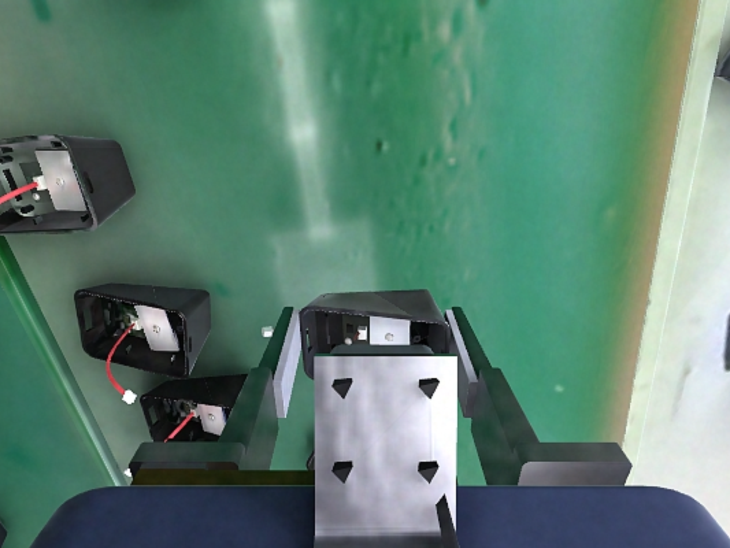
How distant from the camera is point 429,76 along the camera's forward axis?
223 mm

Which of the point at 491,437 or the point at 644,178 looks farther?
the point at 644,178

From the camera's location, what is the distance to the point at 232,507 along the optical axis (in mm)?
88

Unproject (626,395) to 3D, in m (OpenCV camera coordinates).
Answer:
(0.220, 0.102, 0.349)

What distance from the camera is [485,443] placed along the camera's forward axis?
134 millimetres

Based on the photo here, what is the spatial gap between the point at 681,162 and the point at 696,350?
0.183m

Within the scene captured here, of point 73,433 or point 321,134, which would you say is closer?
point 321,134

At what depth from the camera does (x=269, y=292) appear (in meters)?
0.251

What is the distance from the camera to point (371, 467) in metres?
0.079

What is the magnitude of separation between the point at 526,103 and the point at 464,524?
0.227 m

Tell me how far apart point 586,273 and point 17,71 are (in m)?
0.344

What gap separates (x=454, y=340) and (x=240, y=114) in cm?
15.4

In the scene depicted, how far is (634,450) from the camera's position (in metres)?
0.378

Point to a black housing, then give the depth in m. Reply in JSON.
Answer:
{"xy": [136, 341], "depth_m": 0.238}

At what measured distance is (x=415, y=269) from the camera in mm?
265

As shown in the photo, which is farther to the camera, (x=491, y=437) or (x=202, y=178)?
(x=202, y=178)

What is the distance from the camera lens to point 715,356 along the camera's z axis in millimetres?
369

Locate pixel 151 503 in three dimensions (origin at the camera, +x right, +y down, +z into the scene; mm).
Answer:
(-46, 49, 89)
